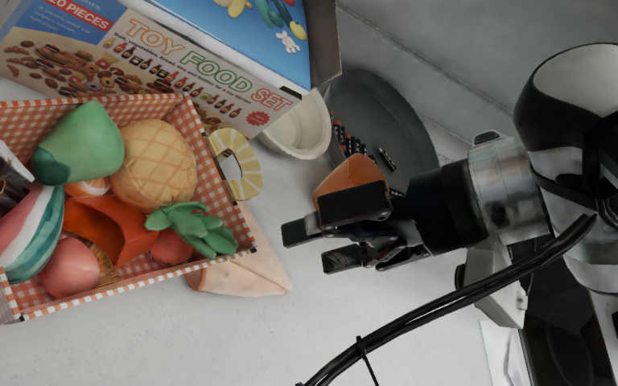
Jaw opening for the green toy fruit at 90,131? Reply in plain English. The span of the green toy fruit at 90,131 from edge to edge is 6 cm.
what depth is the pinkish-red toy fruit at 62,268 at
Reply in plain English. The range from the camera to the pinkish-red toy fruit at 62,268 is 65 cm.
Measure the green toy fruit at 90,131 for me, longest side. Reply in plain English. In real life, the green toy fruit at 90,131 is about 8 cm long.
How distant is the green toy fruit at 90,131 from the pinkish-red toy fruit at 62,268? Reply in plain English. The real-world distance between the pinkish-red toy fruit at 62,268 and the green toy fruit at 90,131 is approximately 12 cm.
